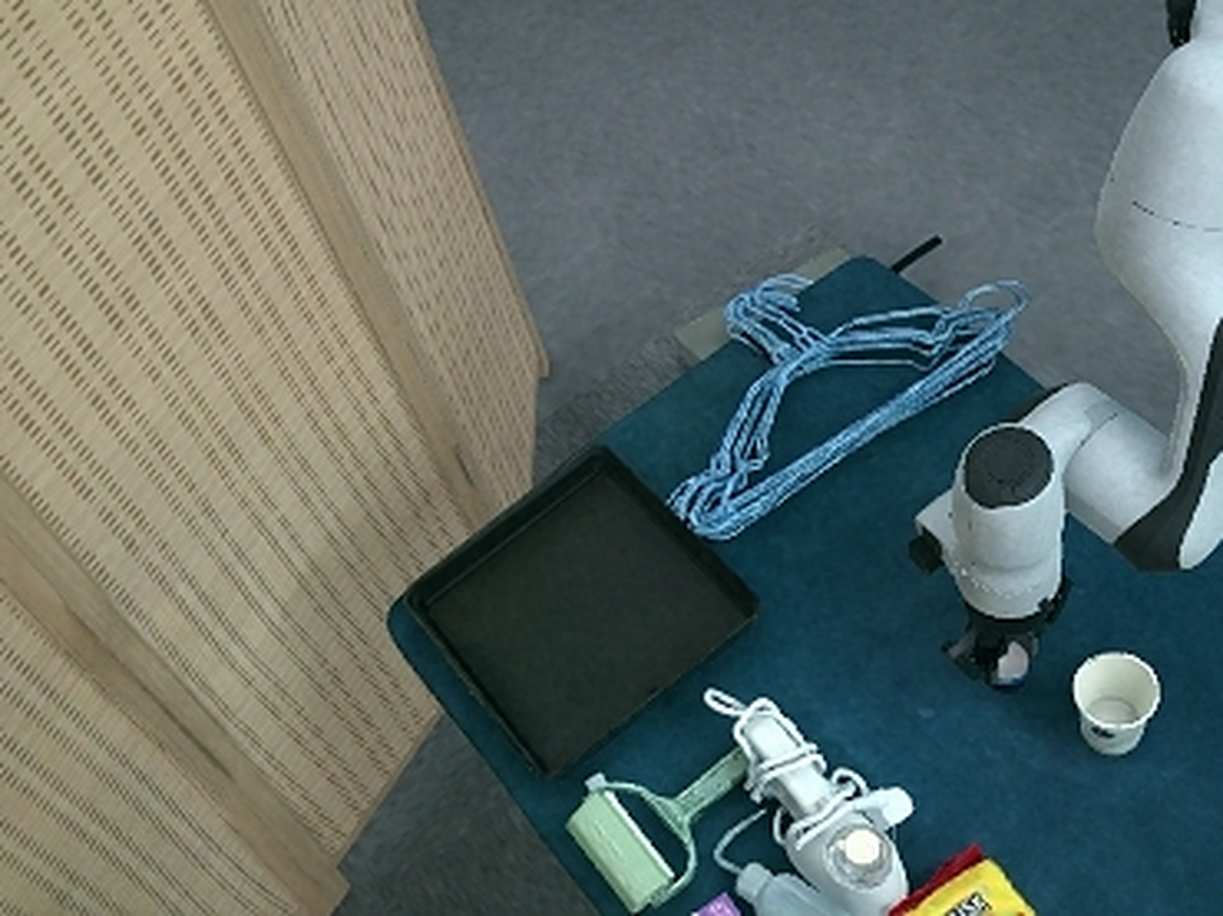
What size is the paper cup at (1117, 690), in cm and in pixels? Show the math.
Real size ≈ 9.4 cm
Opposite edges: (1117, 651), (1117, 753)
Size in pixels = 753 − 651 = 102 px
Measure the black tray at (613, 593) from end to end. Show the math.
Real size ≈ 28.5 cm
Opposite edges: (472, 692), (687, 524)
Size in pixels = √((687 − 472)² + (692 − 524)²) = 273 px
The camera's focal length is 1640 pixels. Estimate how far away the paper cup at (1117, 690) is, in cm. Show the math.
Depth = focal length × real size / size in pixels = 1640 × 9.4 / 102 = 151.1 cm
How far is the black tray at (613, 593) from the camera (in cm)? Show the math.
Depth = focal length × real size / size in pixels = 1640 × 28.5 / 273 = 171.2 cm
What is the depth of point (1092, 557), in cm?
164.3
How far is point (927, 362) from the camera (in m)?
1.821
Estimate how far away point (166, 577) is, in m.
1.837
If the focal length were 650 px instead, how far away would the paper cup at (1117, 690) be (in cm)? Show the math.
Depth = focal length × real size / size in pixels = 650 × 9.4 / 102 = 59.9 cm
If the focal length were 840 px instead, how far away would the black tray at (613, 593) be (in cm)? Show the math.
Depth = focal length × real size / size in pixels = 840 × 28.5 / 273 = 87.7 cm
